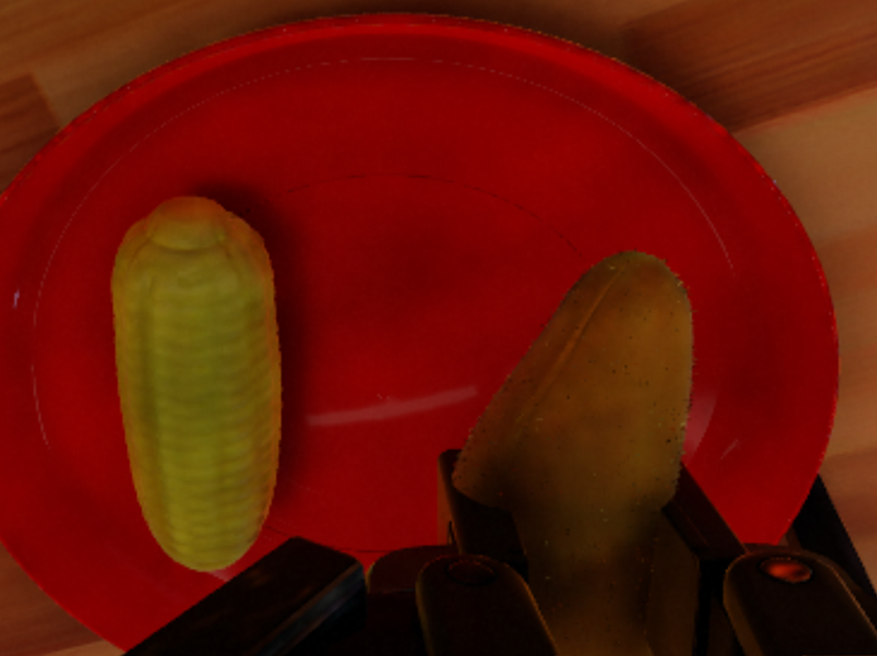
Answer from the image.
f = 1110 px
1. Test: the yellow corn @ <222, 359> width greater than 2 cm?
1. No
2. Yes
2. Yes
2. Find the distance between the yellow corn @ <222, 359> and the camera.
1. 21.0 cm
2. 10.5 cm
3. 5.3 cm
1. 21.0 cm
